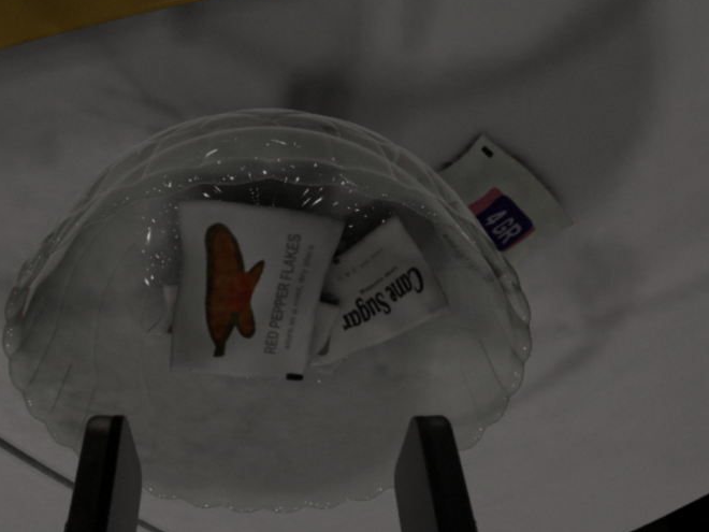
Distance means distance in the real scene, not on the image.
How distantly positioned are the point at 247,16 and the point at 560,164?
99 millimetres

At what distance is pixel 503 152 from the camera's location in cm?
17.8

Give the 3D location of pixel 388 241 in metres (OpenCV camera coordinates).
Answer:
(0.009, -0.007, 0.184)

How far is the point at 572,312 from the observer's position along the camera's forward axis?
0.229 meters

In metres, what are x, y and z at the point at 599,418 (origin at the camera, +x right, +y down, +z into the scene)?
(0.112, 0.071, 0.282)

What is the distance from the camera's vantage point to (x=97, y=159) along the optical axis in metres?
0.167

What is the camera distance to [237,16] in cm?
14.5

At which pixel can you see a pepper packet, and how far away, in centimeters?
(235,330), 18.6 centimeters

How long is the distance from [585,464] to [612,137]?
0.633 feet

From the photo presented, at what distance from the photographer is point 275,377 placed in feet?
0.646

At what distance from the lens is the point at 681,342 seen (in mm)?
253

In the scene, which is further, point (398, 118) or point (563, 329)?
point (563, 329)

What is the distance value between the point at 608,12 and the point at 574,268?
8.9cm

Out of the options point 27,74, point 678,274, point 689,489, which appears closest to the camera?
point 27,74

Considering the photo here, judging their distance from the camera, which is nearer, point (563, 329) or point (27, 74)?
point (27, 74)

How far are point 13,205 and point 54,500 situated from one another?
0.618ft

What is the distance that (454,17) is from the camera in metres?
0.152

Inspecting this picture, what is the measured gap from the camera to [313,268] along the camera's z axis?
179mm
